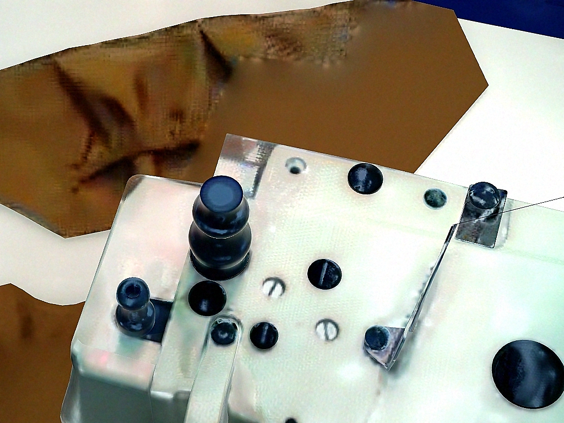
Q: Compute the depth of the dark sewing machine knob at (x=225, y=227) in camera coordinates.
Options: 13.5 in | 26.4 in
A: 13.5 in
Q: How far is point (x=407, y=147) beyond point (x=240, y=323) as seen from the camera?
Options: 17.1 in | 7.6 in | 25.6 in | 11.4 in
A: 11.4 in
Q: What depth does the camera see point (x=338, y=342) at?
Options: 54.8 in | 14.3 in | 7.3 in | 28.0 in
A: 14.3 in
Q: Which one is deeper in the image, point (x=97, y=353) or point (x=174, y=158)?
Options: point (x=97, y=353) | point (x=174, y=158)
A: point (x=174, y=158)
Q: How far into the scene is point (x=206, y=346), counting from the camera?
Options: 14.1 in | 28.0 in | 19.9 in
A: 14.1 in
